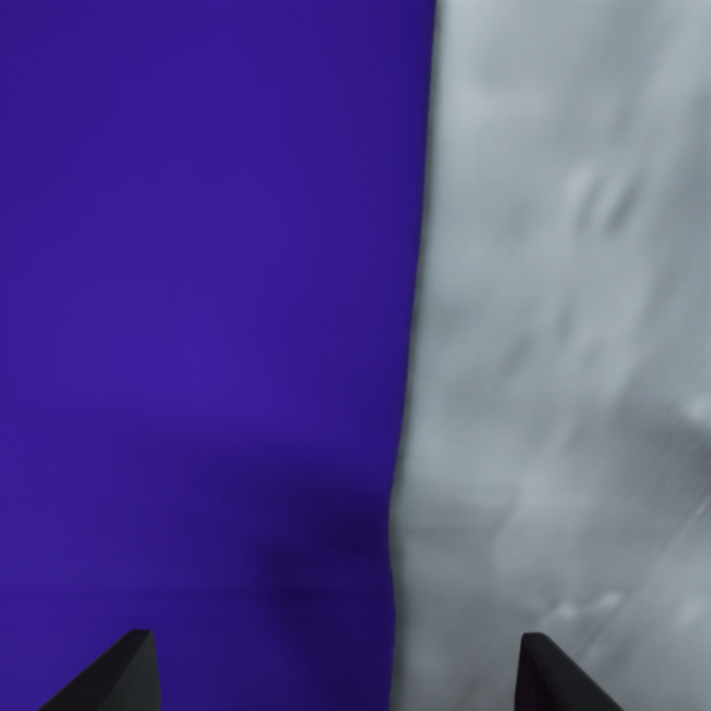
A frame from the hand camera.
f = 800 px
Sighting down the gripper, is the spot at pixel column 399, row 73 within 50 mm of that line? Nope.
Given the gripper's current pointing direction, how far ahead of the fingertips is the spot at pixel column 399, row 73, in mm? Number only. 30
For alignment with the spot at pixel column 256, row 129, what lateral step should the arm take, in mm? 11 left
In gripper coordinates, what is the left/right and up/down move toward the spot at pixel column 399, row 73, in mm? 8 right, 74 up
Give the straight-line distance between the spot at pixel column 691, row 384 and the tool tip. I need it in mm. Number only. 72
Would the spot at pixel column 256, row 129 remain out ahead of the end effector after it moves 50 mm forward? Nope.
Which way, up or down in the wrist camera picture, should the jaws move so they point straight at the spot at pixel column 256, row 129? up
